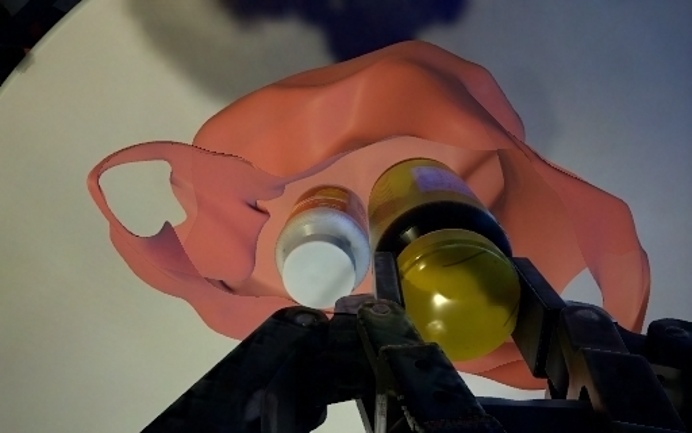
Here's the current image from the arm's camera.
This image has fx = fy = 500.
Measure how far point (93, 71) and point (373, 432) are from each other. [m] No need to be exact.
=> 0.32 m
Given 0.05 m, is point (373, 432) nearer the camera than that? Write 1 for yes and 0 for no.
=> 0
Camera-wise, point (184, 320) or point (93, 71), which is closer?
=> point (93, 71)
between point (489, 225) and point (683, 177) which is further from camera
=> point (683, 177)
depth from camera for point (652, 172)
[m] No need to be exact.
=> 0.34 m
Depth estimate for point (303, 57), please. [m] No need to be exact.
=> 0.32 m
